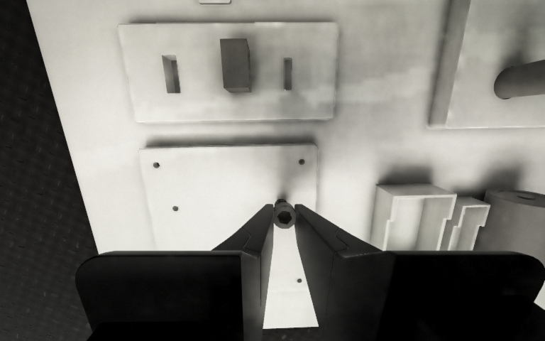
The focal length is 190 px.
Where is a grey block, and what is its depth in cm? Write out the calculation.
Location: (240, 66)
Edge pixels: (222, 66), (250, 64)
Apparent size = √((250 - 222)² + (66 - 64)²) = 28 px
True size ≈ 1.4 cm
Depth = focal length · true size / apparent size = 190 · 1.4 / 28 = 9.5 cm
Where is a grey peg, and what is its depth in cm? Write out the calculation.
Location: (521, 82)
Edge pixels: (518, 65), (521, 96)
Apparent size = √((521 - 518)² + (96 - 65)²) = 31 px
True size ≈ 1.6 cm
Depth = focal length · true size / apparent size = 190 · 1.6 / 31 = 9.8 cm
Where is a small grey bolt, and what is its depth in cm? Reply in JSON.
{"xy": [285, 208], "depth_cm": 10.0}
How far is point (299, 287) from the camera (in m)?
0.14
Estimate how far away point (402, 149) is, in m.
0.13
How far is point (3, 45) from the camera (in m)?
0.11
